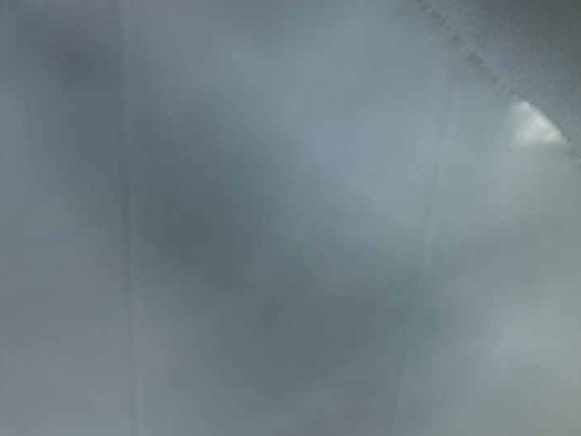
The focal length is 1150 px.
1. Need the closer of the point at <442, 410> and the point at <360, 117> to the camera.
The point at <360, 117>, by the look of it.
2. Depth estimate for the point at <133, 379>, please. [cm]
That's 30.8 centimetres.
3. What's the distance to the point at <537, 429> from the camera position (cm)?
I'd say 35.9 centimetres.
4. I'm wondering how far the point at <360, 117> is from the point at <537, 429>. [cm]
Approximately 14.1 centimetres.
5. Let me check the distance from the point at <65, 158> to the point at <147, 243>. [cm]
3.3 centimetres or so.
